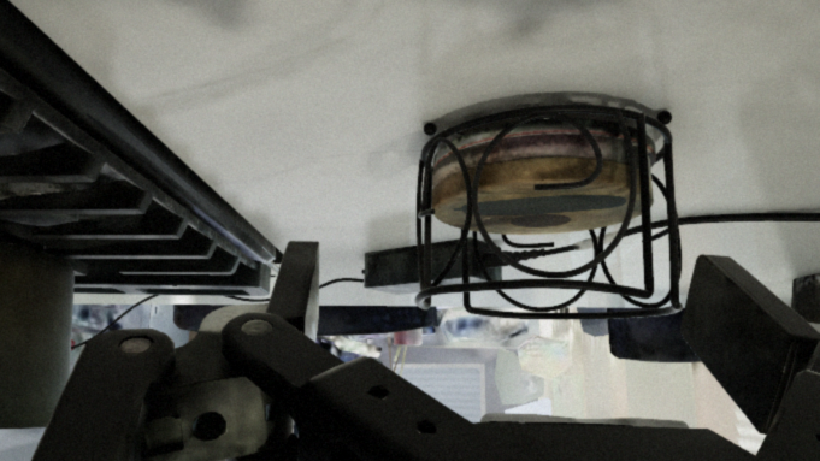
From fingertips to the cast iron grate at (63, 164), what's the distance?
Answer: 220 millimeters.
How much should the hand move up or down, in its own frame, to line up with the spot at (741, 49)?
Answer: 39 millimeters up.
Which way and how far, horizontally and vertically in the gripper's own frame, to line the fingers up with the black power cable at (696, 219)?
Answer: 190 millimeters right / 97 millimeters down.
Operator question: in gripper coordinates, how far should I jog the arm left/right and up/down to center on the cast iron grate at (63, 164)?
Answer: 167 millimeters left / 18 millimeters down.
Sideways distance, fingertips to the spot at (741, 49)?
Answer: 102 millimeters right.
